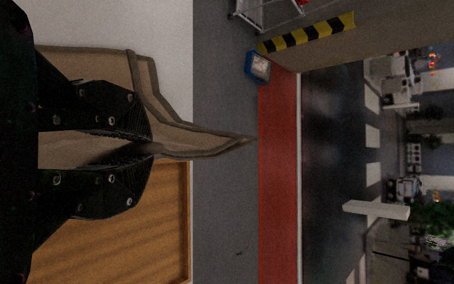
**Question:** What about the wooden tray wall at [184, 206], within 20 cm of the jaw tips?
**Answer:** No.

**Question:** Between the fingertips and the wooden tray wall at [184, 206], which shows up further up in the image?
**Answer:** The fingertips.

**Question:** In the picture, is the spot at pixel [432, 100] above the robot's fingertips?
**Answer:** Yes.

